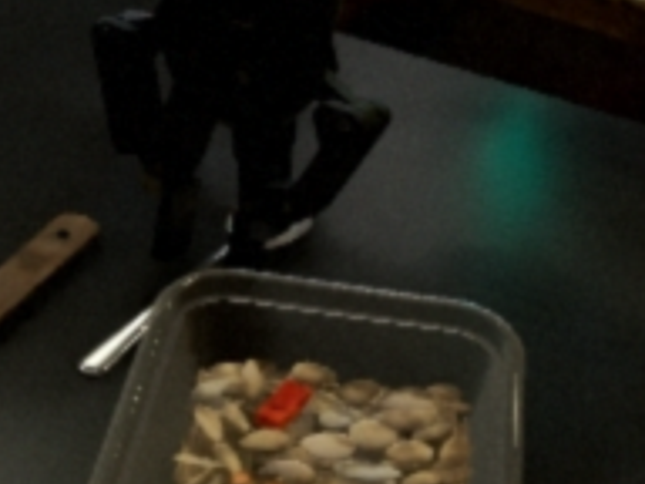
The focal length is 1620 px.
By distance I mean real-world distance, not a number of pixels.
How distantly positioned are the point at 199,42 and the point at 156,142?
0.057m

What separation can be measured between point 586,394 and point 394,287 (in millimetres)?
104

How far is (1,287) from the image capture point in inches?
27.44

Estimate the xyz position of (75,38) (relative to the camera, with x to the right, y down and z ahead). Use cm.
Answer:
(-13.8, -11.4, 90.4)

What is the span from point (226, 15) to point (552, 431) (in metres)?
0.214

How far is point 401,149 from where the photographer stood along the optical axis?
836 millimetres

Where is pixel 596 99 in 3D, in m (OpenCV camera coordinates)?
(0.160, -0.084, 0.940)

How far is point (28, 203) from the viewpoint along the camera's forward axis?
0.766 metres

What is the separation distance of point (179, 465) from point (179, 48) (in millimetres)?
194

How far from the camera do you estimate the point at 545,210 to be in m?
0.800

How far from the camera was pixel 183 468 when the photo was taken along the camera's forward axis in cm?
57.7

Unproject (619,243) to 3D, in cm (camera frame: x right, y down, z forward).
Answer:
(14.4, 0.1, 78.0)

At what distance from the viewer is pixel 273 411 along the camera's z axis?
591 millimetres

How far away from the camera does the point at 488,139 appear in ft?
2.795

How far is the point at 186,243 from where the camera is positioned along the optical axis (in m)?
0.733

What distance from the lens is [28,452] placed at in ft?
2.059
